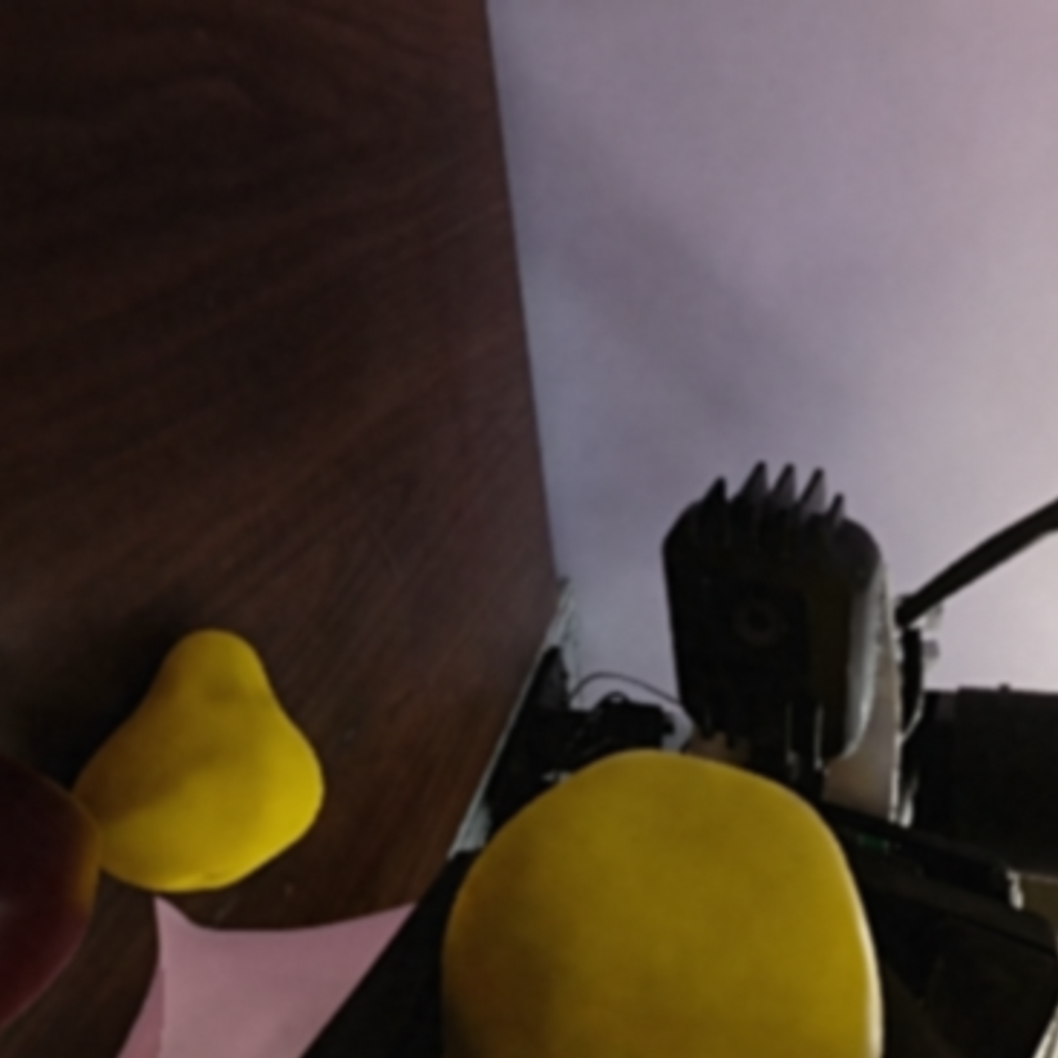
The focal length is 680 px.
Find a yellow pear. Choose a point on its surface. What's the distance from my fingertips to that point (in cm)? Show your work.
Where the fingertips would meet: pixel (627, 886), depth ≈ 9.4 cm
Yellow pear: pixel (203, 742), depth ≈ 20.4 cm
Ahead = object depth - fingertip depth = 20.4 - 9.4 = 11.0 cm
Right of the fingertips ≈ -12.6 cm
Down from the fingertips ≈ 0.7 cm
Straight-line distance = √(ahead² + right² + down²) = √(11.0² + (-12.6)² + 0.7²) = 16.7 cm
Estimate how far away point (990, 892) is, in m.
0.136
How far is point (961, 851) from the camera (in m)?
0.146
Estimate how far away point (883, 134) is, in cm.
52.8
